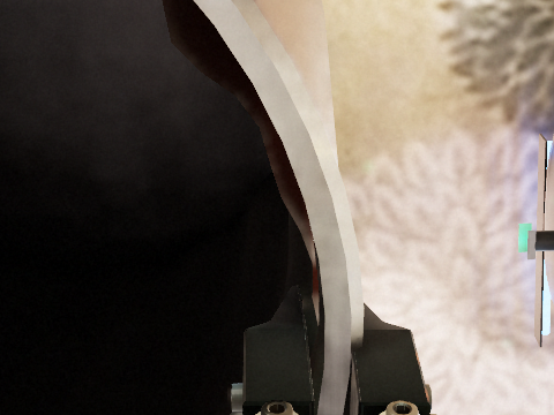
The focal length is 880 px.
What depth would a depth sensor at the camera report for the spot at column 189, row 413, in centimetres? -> ~28 centimetres
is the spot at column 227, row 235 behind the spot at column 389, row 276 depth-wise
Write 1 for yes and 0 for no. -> 0
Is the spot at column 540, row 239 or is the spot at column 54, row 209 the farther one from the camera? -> the spot at column 540, row 239
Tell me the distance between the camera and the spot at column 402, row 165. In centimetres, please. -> ~129 centimetres
